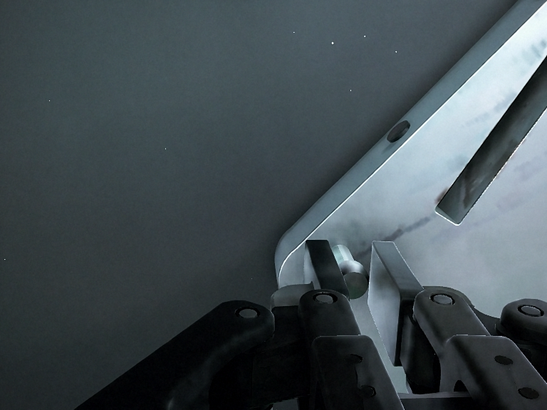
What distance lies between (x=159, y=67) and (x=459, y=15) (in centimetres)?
10.5

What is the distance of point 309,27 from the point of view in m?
0.18

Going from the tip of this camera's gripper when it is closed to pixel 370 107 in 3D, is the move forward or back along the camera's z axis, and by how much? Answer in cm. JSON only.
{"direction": "forward", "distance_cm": 2.2}

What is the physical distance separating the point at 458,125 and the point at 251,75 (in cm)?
7.1

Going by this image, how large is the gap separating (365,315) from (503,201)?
2.42 inches

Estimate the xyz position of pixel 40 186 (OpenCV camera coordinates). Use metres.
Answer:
(-0.084, -0.007, 0.195)

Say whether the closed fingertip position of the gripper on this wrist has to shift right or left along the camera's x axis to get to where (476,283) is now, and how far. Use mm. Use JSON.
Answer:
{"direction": "right", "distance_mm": 49}

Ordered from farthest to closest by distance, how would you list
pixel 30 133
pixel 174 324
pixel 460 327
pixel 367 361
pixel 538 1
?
1. pixel 174 324
2. pixel 30 133
3. pixel 538 1
4. pixel 460 327
5. pixel 367 361

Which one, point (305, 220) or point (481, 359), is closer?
point (481, 359)

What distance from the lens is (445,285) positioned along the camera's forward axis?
19.0 centimetres

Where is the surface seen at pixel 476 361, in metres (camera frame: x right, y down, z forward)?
(0.036, 0.028, 0.094)

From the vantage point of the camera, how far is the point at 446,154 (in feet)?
0.58

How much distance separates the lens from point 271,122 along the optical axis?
0.630 ft

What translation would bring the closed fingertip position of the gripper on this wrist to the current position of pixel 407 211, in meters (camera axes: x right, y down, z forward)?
(0.022, -0.018, 0.010)

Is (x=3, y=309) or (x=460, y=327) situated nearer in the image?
(x=460, y=327)

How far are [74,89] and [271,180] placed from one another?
76mm

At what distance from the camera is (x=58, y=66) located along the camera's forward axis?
183mm

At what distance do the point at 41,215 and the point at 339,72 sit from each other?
120mm

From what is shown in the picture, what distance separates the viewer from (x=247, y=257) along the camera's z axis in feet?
0.68

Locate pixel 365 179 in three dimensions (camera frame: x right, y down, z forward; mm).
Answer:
(30, -9, 178)

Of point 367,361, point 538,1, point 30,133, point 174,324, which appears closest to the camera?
point 367,361

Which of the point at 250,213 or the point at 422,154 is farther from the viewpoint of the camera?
the point at 250,213

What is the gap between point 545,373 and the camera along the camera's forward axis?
0.420 ft

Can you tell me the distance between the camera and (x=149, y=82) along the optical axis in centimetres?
18.6

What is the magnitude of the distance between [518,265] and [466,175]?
1.44 inches

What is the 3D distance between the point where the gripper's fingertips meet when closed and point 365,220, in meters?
0.02

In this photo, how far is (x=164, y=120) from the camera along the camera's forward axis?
0.19 metres
